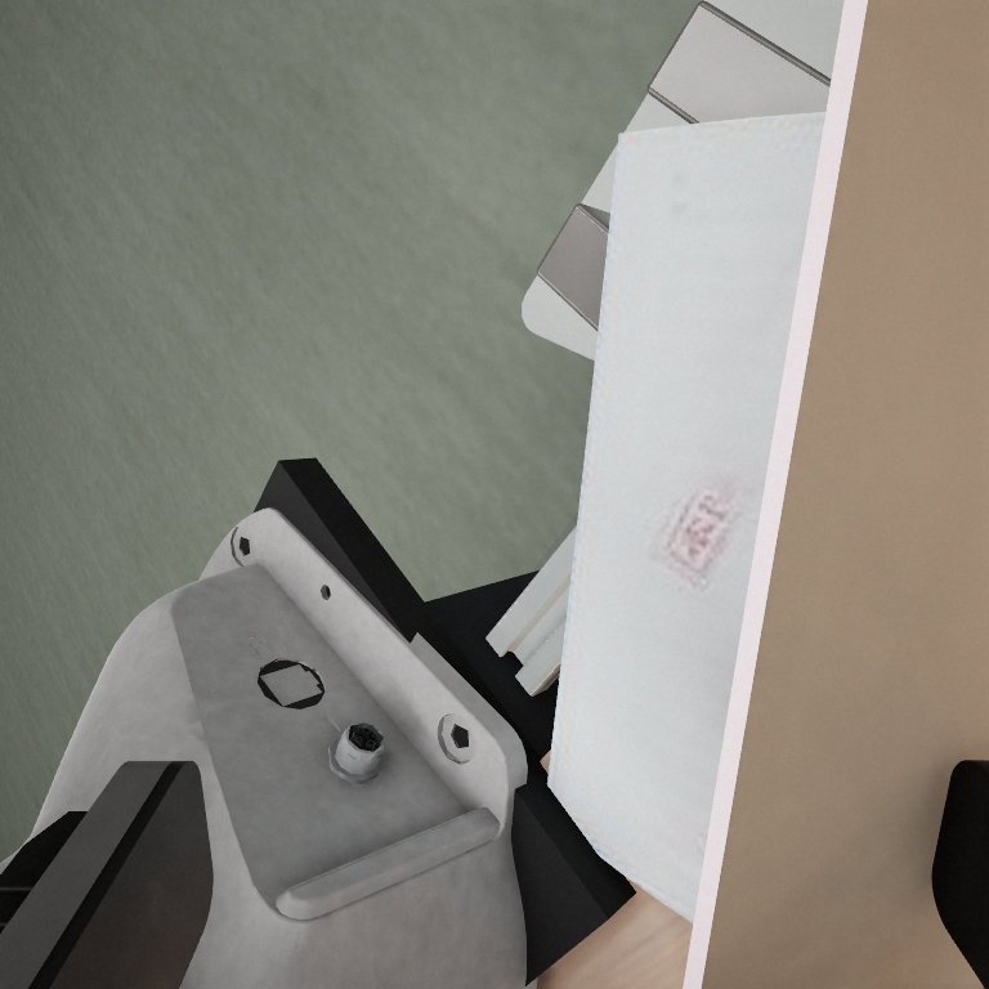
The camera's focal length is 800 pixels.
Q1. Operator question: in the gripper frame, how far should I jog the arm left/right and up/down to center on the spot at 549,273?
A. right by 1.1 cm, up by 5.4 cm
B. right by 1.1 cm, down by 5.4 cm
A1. A. right by 1.1 cm, up by 5.4 cm

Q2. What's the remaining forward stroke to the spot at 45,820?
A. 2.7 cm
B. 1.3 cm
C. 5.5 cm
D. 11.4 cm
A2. D. 11.4 cm

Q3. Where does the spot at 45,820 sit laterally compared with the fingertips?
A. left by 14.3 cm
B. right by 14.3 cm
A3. A. left by 14.3 cm

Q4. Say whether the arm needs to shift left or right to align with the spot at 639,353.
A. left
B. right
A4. B. right

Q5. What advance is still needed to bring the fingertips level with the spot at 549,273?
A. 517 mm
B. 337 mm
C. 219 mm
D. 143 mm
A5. C. 219 mm

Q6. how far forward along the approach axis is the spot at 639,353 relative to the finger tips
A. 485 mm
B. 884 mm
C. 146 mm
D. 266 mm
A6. C. 146 mm

